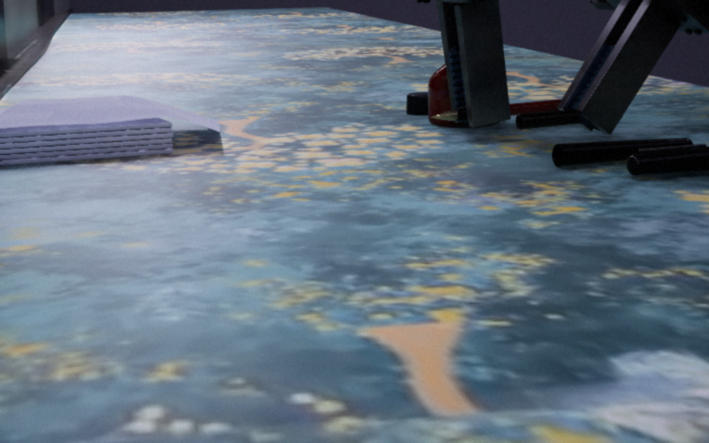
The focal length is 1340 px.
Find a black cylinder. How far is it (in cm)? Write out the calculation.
Pixel: (569, 116)
Opposite edges: (516, 122), (578, 117)
Apparent size = sqrt((578 - 516)^2 + (122 - 117)^2) = 62 px
True size ≈ 3.4 cm
Depth = focal length * true size / apparent size = 1340 * 3.4 / 62 = 73.5 cm
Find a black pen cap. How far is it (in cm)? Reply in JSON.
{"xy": [650, 166], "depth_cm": 61.9}
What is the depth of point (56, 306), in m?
0.41
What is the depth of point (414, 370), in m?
0.34
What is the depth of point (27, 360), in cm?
35.6
